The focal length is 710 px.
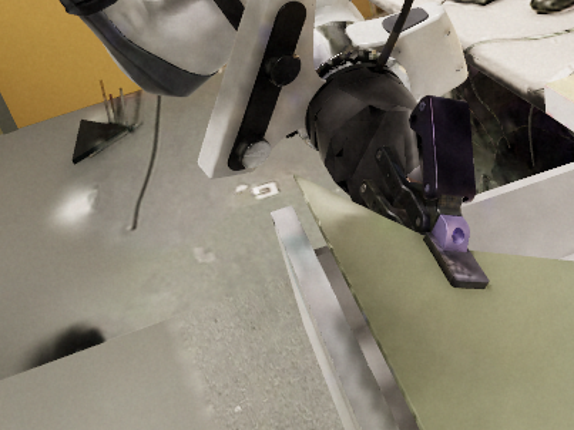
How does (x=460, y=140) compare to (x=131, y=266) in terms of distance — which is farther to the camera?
(x=131, y=266)

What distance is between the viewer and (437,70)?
49.5cm

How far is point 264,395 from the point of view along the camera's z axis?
62.82 inches

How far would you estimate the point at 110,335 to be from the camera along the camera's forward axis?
1.905 meters

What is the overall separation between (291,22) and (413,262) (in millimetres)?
161

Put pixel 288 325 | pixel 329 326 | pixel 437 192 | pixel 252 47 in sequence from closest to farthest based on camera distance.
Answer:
pixel 437 192
pixel 252 47
pixel 329 326
pixel 288 325

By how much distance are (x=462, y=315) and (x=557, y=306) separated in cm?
6.7

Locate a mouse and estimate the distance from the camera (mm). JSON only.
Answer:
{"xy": [540, 3], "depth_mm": 1142}

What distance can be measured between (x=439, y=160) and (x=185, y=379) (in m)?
1.422

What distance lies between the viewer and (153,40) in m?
0.475

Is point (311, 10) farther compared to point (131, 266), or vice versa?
point (131, 266)

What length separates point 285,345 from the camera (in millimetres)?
1711

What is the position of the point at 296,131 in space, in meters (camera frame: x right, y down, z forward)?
(0.007, -0.060, 0.507)

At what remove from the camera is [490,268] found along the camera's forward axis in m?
0.382

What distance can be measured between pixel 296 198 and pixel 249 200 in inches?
6.49

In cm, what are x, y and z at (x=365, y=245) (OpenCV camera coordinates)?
(4.0, 1.6, 36.2)

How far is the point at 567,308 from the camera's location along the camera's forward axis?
1.229ft

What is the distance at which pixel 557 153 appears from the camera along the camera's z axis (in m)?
1.818
